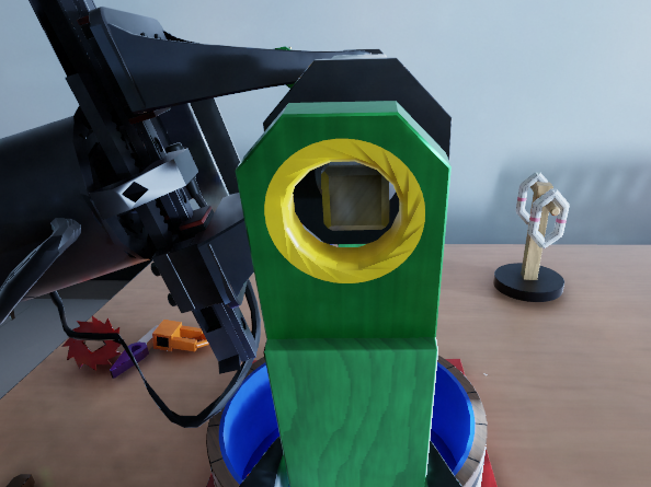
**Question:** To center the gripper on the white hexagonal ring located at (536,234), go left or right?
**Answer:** right

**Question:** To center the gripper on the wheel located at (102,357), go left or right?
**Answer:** left

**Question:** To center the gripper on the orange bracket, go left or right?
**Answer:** left

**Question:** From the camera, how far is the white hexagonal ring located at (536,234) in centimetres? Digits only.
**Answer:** 36.7

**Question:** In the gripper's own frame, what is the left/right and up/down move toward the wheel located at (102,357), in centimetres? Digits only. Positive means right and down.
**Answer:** [-18.1, 10.5]

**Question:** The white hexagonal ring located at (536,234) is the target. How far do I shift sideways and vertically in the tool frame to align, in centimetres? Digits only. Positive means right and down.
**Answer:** [13.5, 4.5]

